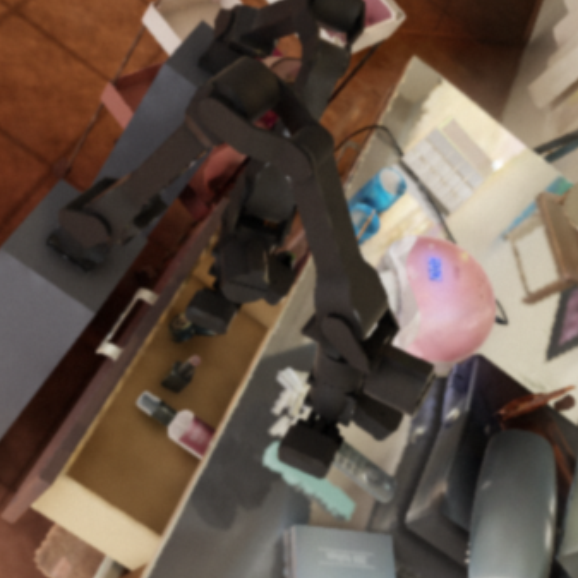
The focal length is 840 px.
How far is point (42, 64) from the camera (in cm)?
226.6
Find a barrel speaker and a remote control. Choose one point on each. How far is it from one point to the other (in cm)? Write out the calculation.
Barrel speaker: at (523, 458), depth: about 105.4 cm
Remote control: at (352, 469), depth: about 105.9 cm
Offset across the image: about 21.5 cm
Depth offset = 105.9 - 105.4 = 0.5 cm
Total distance = sqrt(offset across the image^2 + depth offset^2) = sqrt(21.5^2 + 0.5^2) = 21.5 cm
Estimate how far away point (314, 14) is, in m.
1.02
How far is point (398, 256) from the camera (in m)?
1.35
